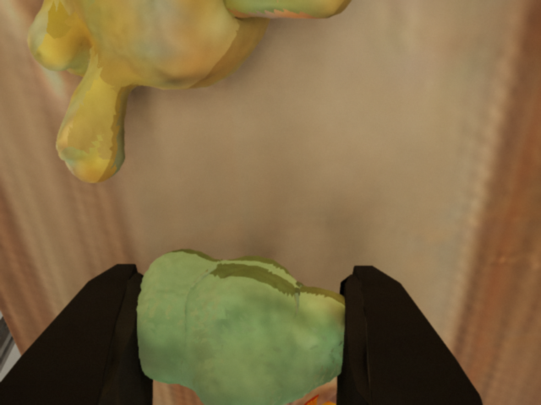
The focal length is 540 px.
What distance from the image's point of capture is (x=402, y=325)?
0.284ft

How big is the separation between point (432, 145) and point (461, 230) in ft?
0.09

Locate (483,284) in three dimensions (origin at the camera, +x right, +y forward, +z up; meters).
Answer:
(0.060, 0.153, -0.023)

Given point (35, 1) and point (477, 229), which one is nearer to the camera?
point (35, 1)

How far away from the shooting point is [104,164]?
8.9cm

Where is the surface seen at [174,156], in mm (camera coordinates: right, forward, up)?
(-23, 130, 11)

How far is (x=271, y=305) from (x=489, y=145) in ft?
0.24

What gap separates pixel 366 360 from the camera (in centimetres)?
8.2

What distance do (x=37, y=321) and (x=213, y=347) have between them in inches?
3.97

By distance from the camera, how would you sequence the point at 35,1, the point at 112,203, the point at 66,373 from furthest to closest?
the point at 112,203 → the point at 35,1 → the point at 66,373

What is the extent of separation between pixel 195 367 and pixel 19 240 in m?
0.08

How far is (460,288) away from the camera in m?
0.15

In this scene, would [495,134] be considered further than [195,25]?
Yes

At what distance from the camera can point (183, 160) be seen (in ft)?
0.43

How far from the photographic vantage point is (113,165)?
90 mm

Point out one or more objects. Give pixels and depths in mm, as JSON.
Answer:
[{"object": "green broccoli", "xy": [256, 354], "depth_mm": 83}]

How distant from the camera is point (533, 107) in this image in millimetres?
122

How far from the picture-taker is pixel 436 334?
3.33 inches
